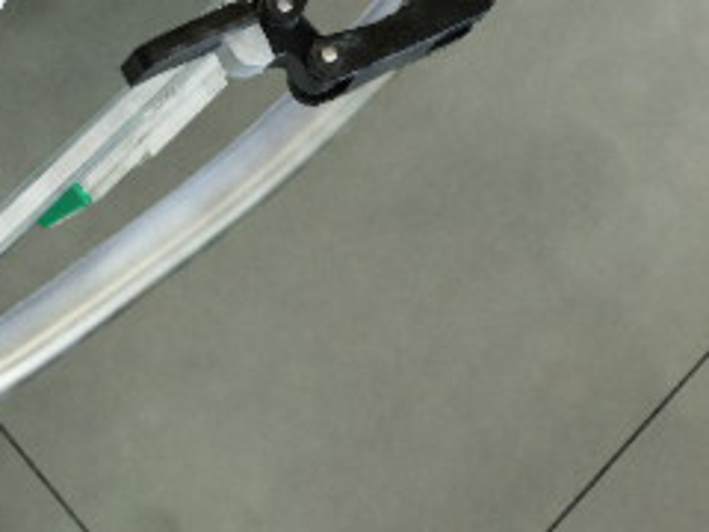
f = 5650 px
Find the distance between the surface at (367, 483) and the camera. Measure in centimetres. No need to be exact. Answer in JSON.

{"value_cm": 289}

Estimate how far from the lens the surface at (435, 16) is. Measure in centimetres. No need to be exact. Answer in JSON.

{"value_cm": 160}

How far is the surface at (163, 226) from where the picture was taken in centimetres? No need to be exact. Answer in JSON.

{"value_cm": 189}

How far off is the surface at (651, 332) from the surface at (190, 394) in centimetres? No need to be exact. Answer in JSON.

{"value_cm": 30}

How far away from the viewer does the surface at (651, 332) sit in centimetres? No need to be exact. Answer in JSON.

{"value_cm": 303}

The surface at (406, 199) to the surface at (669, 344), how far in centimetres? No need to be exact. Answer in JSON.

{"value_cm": 18}

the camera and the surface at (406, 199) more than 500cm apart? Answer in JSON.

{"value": false}

